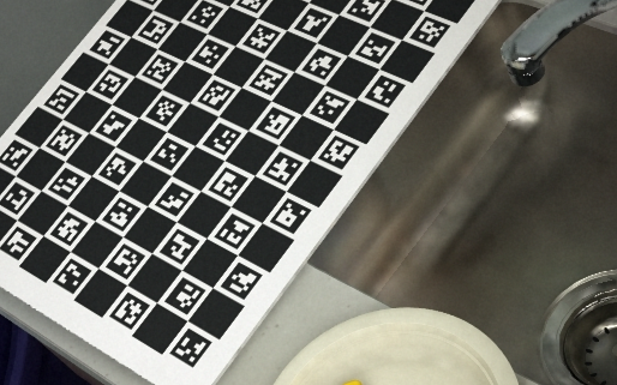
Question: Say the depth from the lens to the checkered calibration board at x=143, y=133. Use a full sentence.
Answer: Judging by eye, the checkered calibration board at x=143, y=133 is 1.22 m from the camera.

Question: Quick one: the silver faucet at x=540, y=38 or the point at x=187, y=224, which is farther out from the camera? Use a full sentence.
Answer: Of the point at x=187, y=224 and the silver faucet at x=540, y=38, the one with the larger depth is the point at x=187, y=224.

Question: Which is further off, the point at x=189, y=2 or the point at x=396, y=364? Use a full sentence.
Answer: Depth comparison of the point at x=189, y=2 and the point at x=396, y=364: the farther is the point at x=189, y=2.

